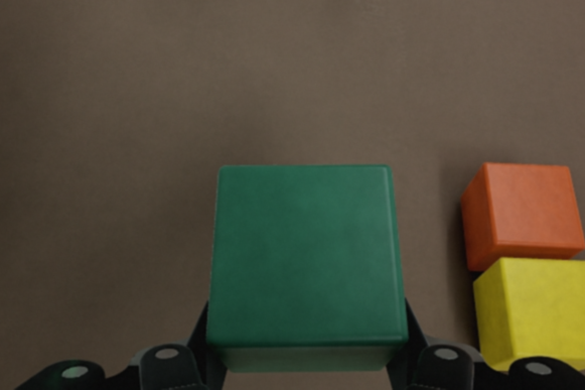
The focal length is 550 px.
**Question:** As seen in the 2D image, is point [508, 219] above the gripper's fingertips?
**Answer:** Yes.

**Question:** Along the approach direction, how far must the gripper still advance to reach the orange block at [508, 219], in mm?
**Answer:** The orange block at [508, 219]: 126 millimeters.

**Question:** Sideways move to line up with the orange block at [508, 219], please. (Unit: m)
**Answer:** Close to 0.110 meters to the right.

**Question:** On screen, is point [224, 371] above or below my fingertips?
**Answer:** Point [224, 371] appears below the fingertips in the photo.

